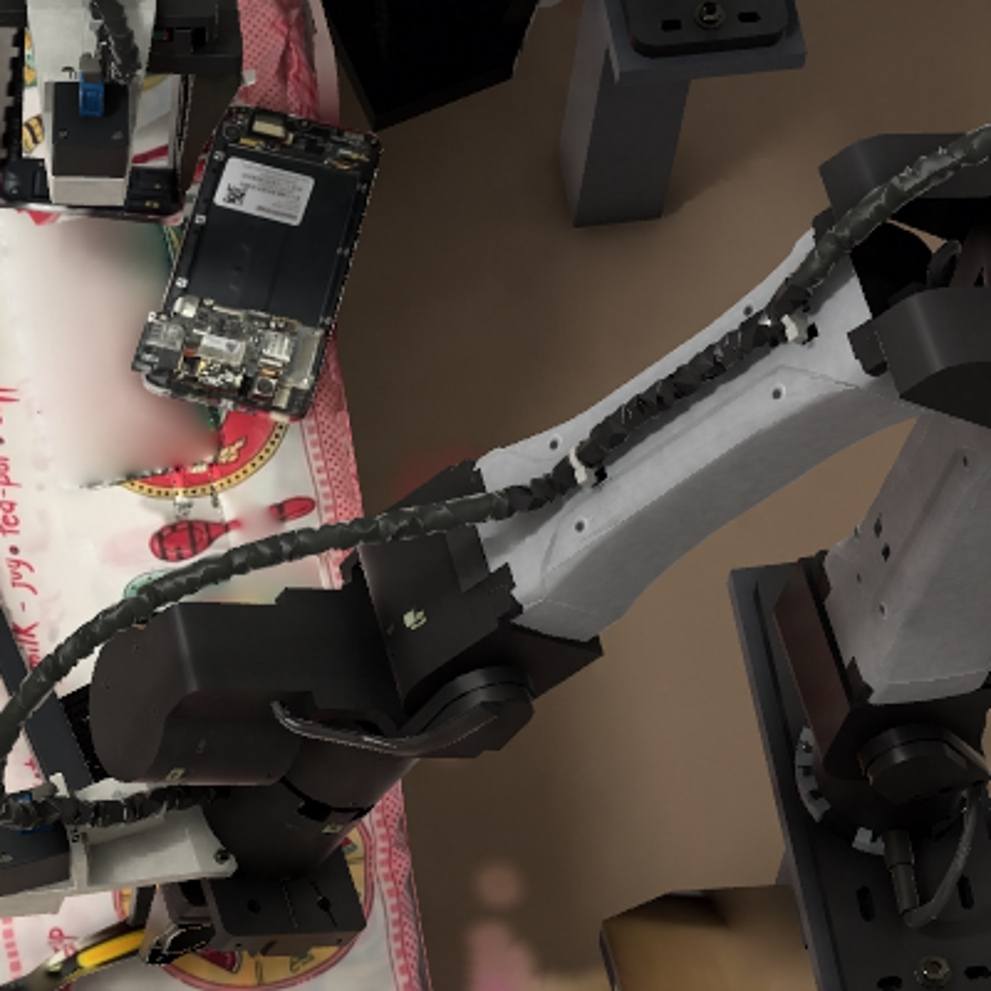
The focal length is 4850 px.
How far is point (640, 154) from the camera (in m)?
2.347
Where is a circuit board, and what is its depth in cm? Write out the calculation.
Position in the image: (209, 340)
Endpoints: (144, 328), (289, 364)
Apparent size = sqrt((289 - 144)^2 + (364 - 328)^2) = 149 px
Physical size: about 6.4 cm
Depth = focal length * physical size / apparent size = 4850 * 6.4 / 149 = 208.3 cm
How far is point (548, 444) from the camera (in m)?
1.677
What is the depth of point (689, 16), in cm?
213.0
